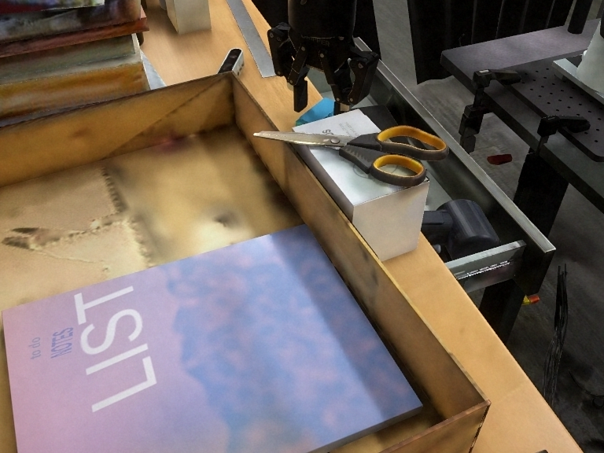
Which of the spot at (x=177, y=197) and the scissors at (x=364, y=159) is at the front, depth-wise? scissors at (x=364, y=159)
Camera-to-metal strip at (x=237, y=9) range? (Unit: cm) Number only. 103.1
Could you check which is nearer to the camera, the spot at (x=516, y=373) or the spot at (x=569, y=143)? spot at (x=516, y=373)
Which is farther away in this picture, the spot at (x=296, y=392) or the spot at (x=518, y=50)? spot at (x=518, y=50)
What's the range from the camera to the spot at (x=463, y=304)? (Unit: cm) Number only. 58.2
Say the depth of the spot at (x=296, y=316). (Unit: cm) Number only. 55.1
